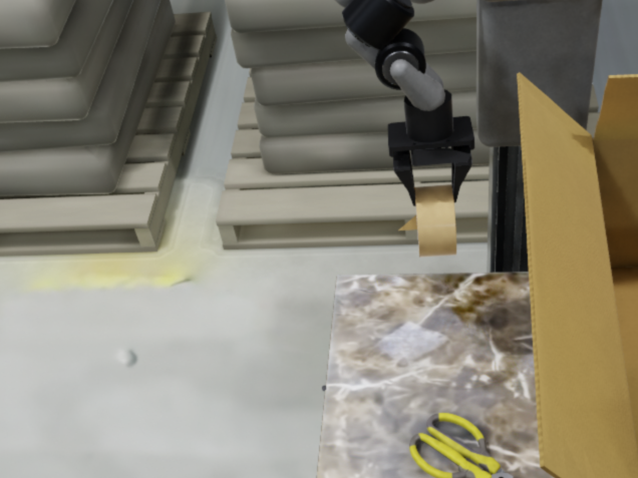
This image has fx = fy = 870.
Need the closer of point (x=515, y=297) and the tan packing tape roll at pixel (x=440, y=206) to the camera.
tan packing tape roll at pixel (x=440, y=206)

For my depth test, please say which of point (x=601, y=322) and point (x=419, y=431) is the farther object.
point (x=419, y=431)

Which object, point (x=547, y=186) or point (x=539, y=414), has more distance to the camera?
point (x=547, y=186)

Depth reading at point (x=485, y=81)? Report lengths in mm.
1313

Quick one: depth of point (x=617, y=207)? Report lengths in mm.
1222

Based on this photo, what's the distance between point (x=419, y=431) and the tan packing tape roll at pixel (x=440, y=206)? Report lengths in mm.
306

